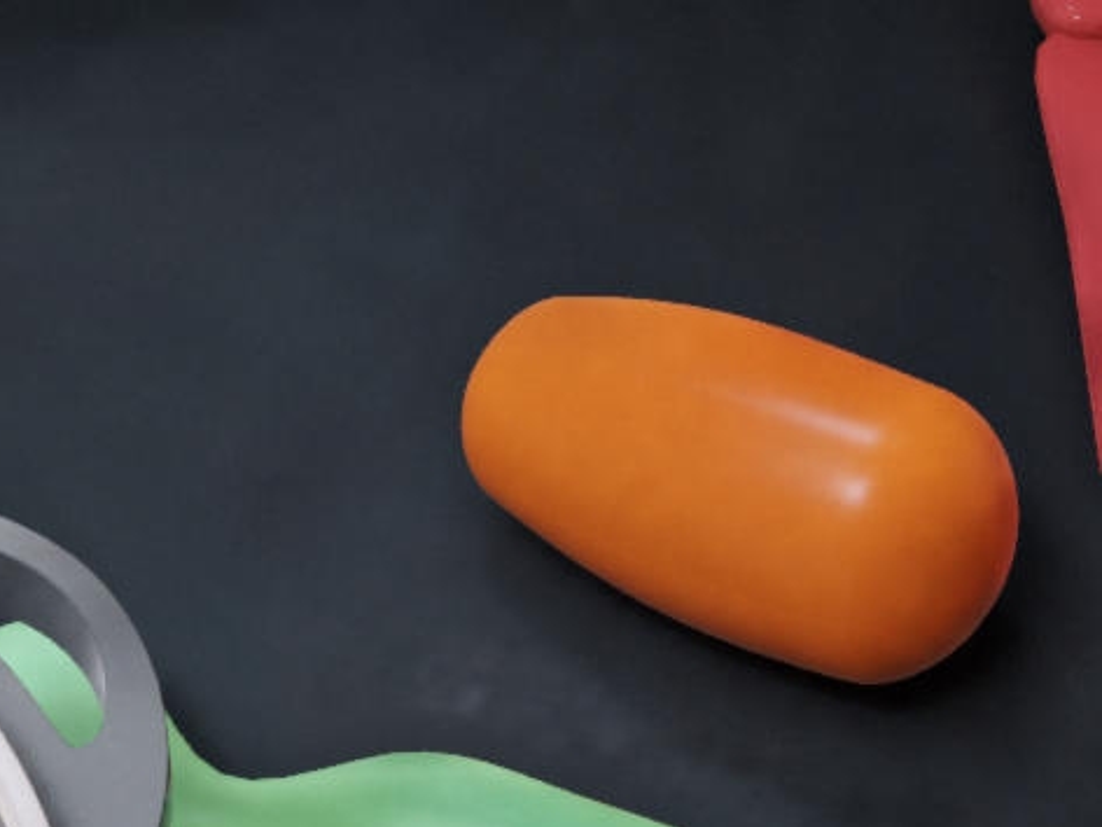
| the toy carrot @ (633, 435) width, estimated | 0.032 m |
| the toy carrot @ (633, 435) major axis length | 0.060 m |
